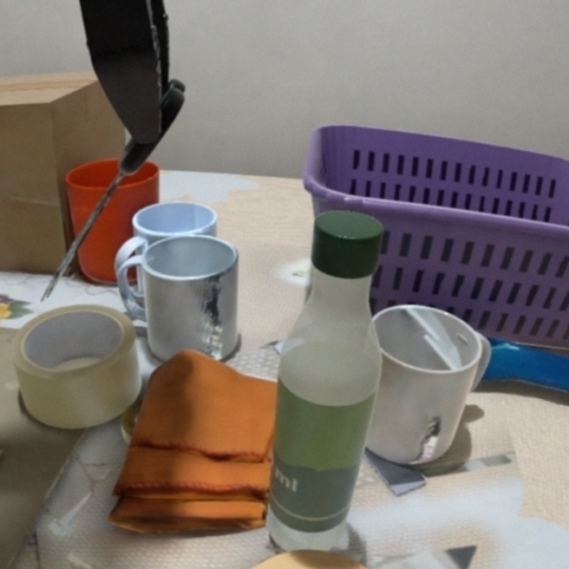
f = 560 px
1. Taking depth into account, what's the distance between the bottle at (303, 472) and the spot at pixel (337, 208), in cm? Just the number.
24
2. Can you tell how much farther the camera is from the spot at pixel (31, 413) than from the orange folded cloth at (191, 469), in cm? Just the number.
6
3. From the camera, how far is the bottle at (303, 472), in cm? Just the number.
26
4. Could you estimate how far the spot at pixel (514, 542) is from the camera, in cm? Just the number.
31
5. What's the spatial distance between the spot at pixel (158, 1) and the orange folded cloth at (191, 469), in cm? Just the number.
28
